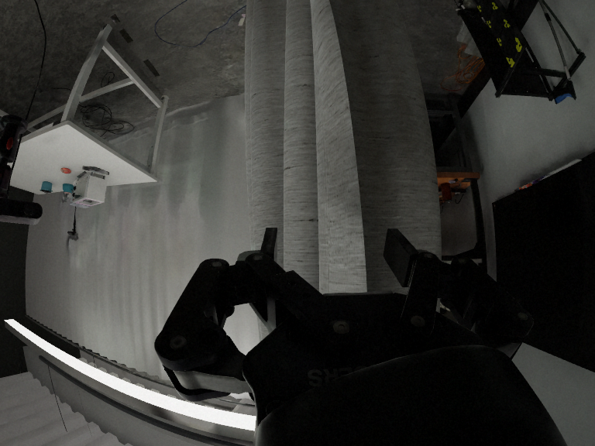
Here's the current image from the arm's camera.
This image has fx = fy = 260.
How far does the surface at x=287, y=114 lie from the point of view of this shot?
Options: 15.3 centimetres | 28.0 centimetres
28.0 centimetres
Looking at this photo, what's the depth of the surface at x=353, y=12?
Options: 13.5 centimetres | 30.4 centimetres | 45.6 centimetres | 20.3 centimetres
30.4 centimetres
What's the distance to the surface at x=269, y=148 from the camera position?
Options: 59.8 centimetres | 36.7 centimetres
36.7 centimetres
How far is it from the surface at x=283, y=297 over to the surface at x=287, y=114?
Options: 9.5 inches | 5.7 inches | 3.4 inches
9.5 inches
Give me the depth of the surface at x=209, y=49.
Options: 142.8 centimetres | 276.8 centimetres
142.8 centimetres
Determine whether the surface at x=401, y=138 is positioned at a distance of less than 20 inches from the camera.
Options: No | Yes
Yes
